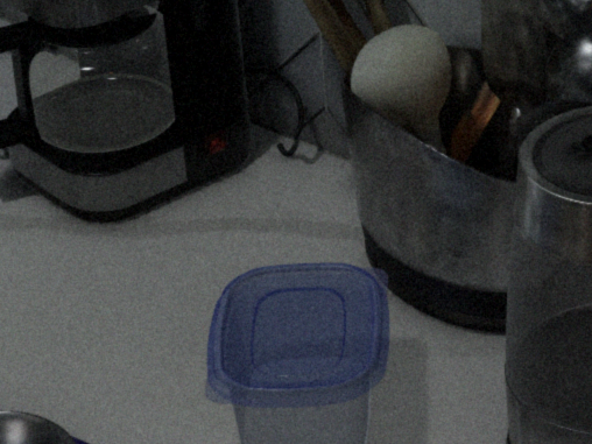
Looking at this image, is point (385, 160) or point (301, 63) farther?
point (301, 63)

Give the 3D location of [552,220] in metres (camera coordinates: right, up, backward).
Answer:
(0.157, 0.001, -1.833)

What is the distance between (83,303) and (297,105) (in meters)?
0.250

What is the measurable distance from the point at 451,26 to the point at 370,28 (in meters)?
0.087

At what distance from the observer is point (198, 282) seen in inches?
86.82

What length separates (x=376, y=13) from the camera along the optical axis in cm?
216.8

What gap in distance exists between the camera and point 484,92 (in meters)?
2.122

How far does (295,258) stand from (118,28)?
0.220 meters

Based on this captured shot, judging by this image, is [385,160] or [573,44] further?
[385,160]

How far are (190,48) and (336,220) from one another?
17.0 cm

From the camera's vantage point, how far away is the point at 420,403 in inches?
80.92

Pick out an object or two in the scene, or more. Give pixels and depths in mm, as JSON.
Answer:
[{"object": "blue plastic kitchenware", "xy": [332, 344], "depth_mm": 2000}]

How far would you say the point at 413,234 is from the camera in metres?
2.102

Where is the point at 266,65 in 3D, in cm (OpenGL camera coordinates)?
(-2.3, 12.2, -235.2)

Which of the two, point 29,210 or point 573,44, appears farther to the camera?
point 29,210

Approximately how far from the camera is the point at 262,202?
2.293m

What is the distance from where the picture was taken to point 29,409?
6.843ft

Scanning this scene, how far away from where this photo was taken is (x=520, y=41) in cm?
207.3
